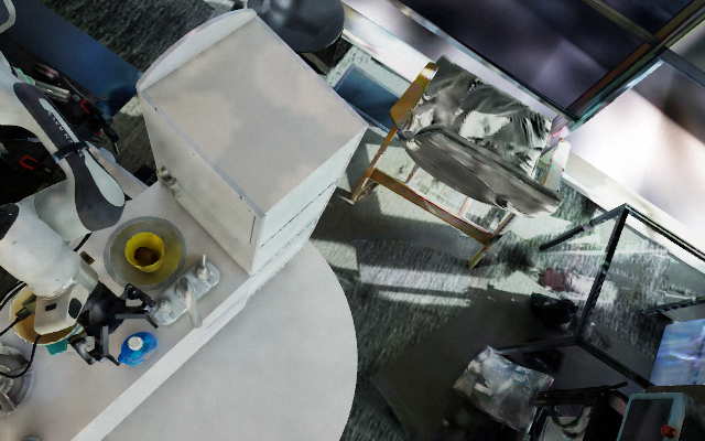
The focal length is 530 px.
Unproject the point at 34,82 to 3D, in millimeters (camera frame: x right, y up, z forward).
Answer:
(-891, 388, 1482)

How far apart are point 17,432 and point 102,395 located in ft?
0.50

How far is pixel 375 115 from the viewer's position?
276.9 cm

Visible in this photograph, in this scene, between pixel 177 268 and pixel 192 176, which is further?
pixel 177 268

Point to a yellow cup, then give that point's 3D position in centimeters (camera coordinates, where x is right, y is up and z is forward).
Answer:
(129, 251), at (-47.2, -6.6, 112.0)

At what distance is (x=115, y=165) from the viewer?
4.163 ft

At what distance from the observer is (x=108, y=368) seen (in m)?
1.04

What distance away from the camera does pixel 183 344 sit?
3.806 feet

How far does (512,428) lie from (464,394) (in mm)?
264

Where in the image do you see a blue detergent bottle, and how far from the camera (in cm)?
(147, 346), 98.0 cm

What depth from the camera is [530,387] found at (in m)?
2.22

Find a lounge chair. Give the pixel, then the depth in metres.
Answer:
(456, 150), 1.694 metres

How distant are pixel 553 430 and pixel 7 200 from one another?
2054mm

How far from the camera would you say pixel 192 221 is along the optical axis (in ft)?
3.85

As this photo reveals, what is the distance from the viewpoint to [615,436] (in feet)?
5.65

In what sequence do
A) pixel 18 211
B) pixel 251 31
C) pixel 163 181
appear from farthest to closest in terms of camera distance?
pixel 163 181 > pixel 251 31 > pixel 18 211

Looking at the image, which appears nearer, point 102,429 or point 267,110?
point 267,110

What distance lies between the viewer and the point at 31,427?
3.207 feet

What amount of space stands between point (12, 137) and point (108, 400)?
2.805 feet

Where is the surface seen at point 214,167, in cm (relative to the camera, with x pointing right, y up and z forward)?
(-21.6, 8.3, 82.6)
